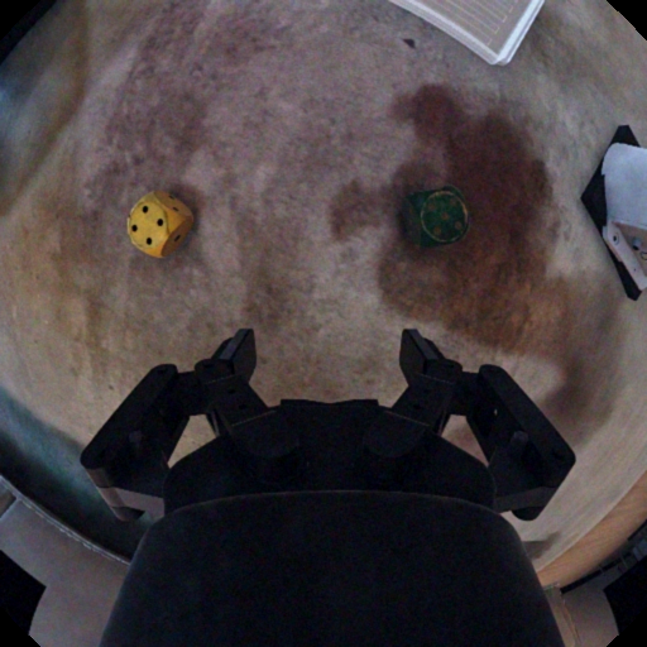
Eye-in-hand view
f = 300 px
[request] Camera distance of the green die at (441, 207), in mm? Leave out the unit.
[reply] 219
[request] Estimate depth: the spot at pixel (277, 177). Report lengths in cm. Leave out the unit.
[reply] 25.7
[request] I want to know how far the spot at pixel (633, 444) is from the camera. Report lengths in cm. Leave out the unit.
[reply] 42.8
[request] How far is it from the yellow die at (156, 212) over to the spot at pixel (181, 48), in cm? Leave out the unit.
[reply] 20.4
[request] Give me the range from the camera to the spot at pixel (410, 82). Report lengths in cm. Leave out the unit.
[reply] 21.8
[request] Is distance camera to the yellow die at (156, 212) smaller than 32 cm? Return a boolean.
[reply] True
